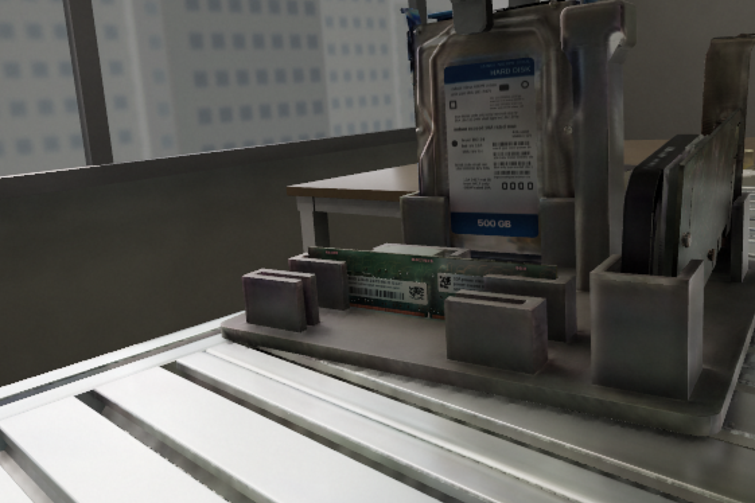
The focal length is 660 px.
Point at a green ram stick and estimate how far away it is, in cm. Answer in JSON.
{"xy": [403, 285], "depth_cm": 32.2}
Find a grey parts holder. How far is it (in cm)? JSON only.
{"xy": [626, 353], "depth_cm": 22.2}
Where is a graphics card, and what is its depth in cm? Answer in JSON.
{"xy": [709, 179], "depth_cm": 26.6}
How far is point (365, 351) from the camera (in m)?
0.280
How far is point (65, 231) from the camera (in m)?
2.071
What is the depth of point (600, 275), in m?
0.222
